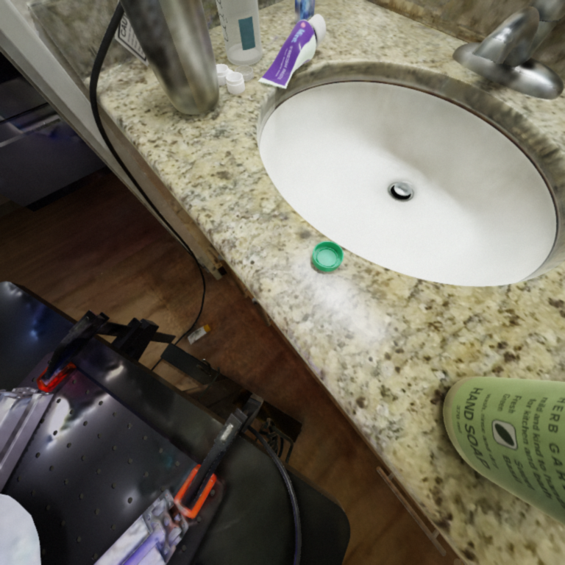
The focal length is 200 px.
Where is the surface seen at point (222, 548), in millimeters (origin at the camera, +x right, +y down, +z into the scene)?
(-64, 283, 217)

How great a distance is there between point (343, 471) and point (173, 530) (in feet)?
2.788

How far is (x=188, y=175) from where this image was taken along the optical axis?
0.253 metres

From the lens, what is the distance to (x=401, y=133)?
41.2cm

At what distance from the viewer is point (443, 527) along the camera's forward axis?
0.136m

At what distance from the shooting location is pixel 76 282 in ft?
3.676

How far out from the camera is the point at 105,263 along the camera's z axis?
115.9 centimetres

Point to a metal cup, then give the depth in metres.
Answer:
[173,25], 0.212 metres

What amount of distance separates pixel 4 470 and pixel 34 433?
0.034 metres

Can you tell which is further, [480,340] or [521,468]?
[480,340]

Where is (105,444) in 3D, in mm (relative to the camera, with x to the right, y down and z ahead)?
(-213, 195, 245)

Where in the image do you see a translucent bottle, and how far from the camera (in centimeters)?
(247,34), 30.8 centimeters

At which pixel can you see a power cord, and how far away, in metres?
[123, 29], 0.308 metres

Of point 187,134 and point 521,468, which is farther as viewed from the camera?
point 187,134

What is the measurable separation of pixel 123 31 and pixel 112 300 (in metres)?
1.115

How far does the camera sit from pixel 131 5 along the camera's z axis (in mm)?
201

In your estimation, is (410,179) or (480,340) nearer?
(480,340)

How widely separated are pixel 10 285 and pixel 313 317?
49.4cm

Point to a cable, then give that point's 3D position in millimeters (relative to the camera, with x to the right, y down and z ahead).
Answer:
(294,507), at (13, 233, 211)

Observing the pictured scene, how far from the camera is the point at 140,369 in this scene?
0.282 m

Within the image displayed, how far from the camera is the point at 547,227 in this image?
0.257 m
